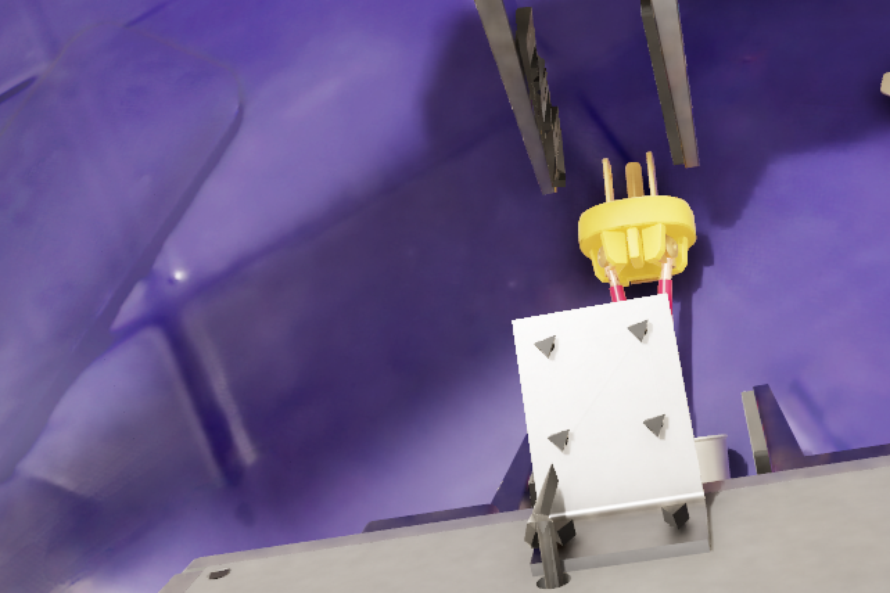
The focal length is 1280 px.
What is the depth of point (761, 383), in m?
0.347
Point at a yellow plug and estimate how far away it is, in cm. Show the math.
Pixel: (670, 223)
Edge pixels: (578, 228), (691, 210)
Size in the image = √((691 − 578)² + (228 − 210)²) = 114 px
Real size ≈ 3.2 cm
Distance = focal length × real size / size in the image = 1280 × 3.2 / 114 = 35.9 cm
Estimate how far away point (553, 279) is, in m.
0.379
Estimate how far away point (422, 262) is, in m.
0.394
